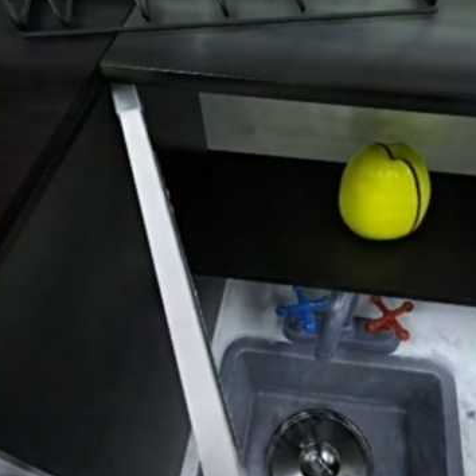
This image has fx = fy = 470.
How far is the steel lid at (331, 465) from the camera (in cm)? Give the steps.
Real size ≈ 12.0 cm
Edges: (265, 456), (374, 472)
Size in the image = √((374 − 265)² + (472 − 456)²) = 110 px
Distance from the camera = focal length × real size ÷ size in the image = 470 × 12.0 ÷ 110 = 51.3 cm
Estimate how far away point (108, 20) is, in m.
0.232
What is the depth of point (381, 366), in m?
0.516
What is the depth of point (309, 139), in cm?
39.0
